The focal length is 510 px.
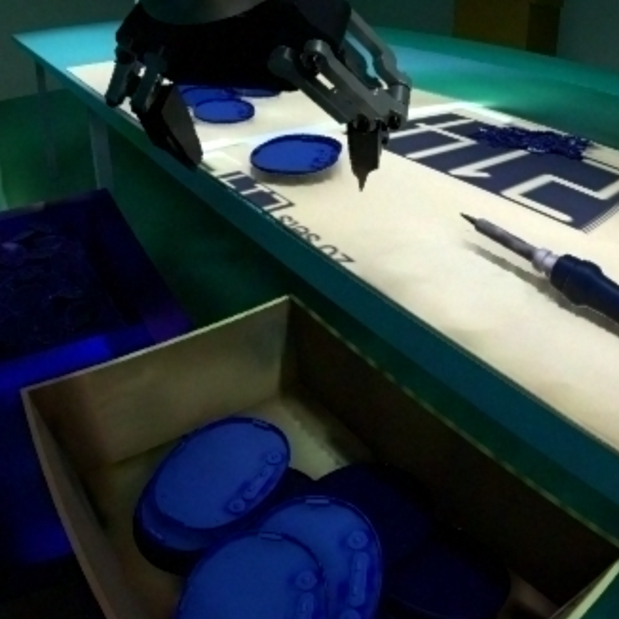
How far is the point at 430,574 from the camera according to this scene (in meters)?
0.211

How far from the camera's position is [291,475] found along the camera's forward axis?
0.266 metres

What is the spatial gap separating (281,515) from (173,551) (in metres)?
0.059

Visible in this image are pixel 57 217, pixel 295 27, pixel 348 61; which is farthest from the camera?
pixel 57 217

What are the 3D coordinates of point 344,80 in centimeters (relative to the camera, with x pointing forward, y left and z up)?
(16.3, -1.2, 7.9)

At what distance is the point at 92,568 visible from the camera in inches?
6.26

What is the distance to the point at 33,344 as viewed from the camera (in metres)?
0.691

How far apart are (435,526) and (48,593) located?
13.14 inches

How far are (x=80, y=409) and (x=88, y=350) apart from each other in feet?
1.474

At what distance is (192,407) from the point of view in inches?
11.55

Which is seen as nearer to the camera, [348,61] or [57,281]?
[348,61]

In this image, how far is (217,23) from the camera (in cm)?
15.5

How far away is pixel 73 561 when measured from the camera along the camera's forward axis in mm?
801

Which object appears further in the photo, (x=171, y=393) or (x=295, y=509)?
(x=171, y=393)

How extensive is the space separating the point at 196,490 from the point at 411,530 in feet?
0.353

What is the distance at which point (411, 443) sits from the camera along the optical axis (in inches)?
9.97

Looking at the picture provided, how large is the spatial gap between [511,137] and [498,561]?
0.360 metres

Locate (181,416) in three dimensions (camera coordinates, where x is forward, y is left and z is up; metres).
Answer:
(0.291, 0.074, -0.065)

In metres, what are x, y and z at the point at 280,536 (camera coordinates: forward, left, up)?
(0.211, 0.012, -0.101)

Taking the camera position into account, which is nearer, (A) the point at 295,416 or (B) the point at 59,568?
(A) the point at 295,416

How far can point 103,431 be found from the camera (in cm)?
26.3

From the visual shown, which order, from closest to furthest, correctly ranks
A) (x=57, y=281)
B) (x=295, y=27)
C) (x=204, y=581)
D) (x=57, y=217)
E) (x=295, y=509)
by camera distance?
1. (x=295, y=27)
2. (x=204, y=581)
3. (x=295, y=509)
4. (x=57, y=281)
5. (x=57, y=217)

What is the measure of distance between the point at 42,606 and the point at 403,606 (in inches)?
12.88
